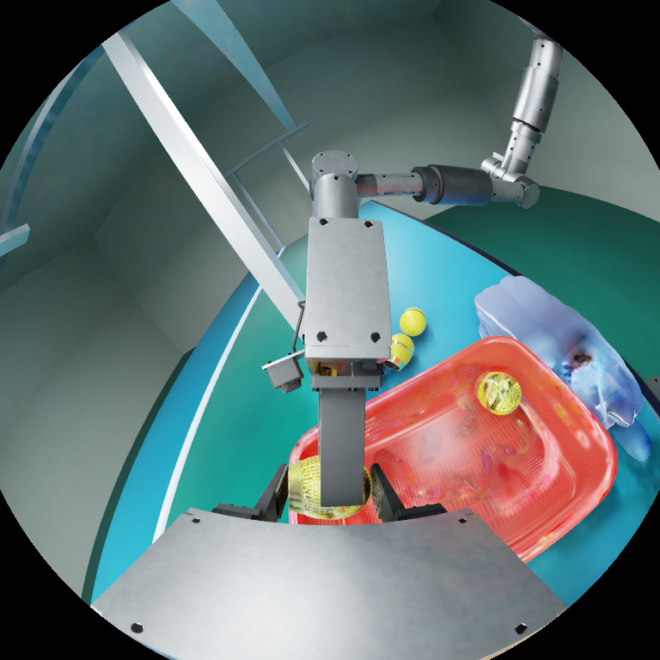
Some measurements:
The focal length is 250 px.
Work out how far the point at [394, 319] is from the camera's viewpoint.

About 0.581 m

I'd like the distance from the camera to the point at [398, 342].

About 0.433 m

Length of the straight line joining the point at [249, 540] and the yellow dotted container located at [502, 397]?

About 0.299 m

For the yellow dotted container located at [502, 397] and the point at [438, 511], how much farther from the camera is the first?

About 0.150 m

